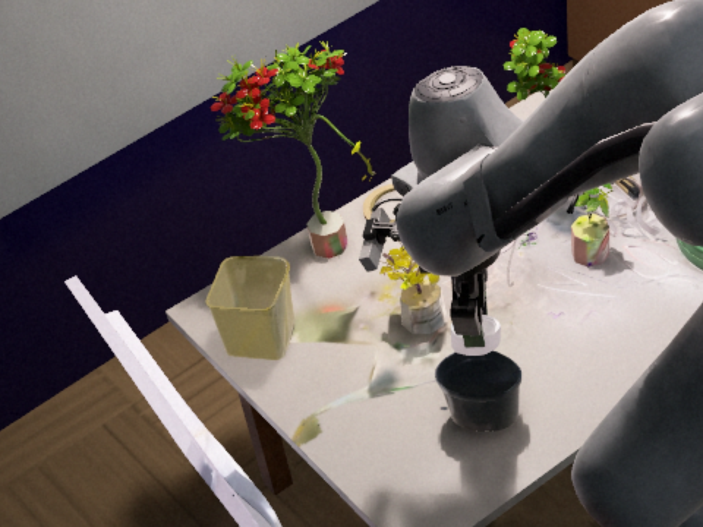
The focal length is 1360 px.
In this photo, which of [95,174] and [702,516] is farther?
[95,174]

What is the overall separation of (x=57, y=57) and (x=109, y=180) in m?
0.247

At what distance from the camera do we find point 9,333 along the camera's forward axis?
220.5 cm

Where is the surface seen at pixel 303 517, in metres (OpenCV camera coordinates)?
(-0.073, 0.388, 2.083)

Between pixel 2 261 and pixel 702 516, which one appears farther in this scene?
pixel 2 261

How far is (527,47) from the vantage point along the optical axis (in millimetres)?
1764

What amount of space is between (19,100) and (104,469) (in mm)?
612

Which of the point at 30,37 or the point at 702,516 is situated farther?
the point at 30,37

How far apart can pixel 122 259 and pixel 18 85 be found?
1.318ft

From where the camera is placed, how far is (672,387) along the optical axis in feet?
3.557

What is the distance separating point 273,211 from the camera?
8.108 feet

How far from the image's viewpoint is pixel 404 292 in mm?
1774

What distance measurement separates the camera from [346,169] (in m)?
2.545

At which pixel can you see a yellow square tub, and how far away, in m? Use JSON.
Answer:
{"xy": [262, 305], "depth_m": 1.826}

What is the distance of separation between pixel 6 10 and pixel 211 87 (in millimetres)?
411

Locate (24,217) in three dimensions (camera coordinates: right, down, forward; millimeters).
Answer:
(-506, -71, 2113)

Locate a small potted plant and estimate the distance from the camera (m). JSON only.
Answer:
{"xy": [582, 239], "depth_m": 1.802}

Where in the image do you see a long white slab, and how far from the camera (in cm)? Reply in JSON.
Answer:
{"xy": [236, 482], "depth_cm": 153.9}

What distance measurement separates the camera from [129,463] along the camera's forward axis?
7.240ft

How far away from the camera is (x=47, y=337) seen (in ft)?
7.425

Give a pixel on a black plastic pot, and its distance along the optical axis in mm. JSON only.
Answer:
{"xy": [478, 381], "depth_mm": 1679}

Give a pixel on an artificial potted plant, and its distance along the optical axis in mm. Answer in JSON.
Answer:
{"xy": [527, 46], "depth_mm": 1767}
